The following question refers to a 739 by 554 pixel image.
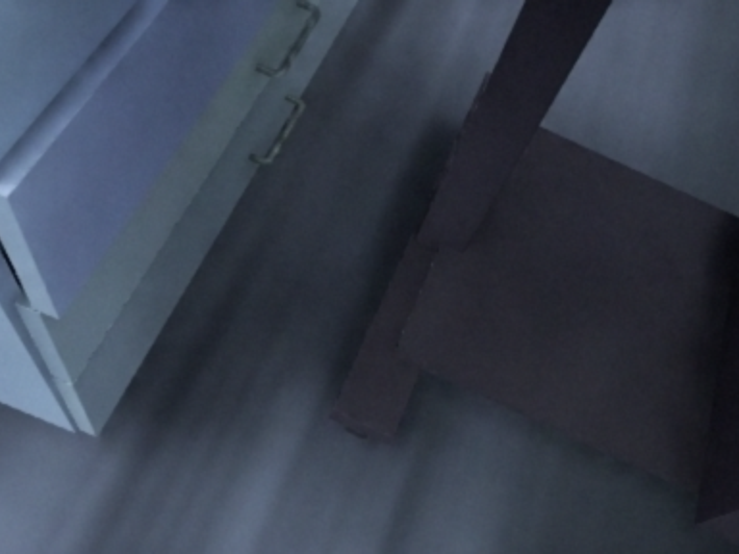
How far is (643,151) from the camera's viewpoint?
118.4 centimetres

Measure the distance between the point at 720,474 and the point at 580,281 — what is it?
263 mm

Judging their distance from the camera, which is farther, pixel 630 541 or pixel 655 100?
pixel 655 100

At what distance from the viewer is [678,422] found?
82.4cm

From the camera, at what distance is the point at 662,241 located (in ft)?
3.10

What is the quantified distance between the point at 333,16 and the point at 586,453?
63.8cm

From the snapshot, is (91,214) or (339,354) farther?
(339,354)

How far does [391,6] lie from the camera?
1.24m

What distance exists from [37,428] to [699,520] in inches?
27.95

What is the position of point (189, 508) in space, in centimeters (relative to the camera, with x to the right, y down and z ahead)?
(-19.3, 24.9, 80.6)

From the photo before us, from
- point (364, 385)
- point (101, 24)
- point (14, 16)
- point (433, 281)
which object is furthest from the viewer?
point (433, 281)

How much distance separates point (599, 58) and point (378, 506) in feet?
2.83

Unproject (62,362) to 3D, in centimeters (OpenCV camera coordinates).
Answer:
(-22.4, 6.3, 55.4)

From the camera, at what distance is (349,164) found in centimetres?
106.6

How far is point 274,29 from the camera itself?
0.72 metres

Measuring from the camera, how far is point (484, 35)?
1.25 m

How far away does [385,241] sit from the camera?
3.327 feet

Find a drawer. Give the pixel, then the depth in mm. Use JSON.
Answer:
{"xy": [158, 279], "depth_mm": 698}
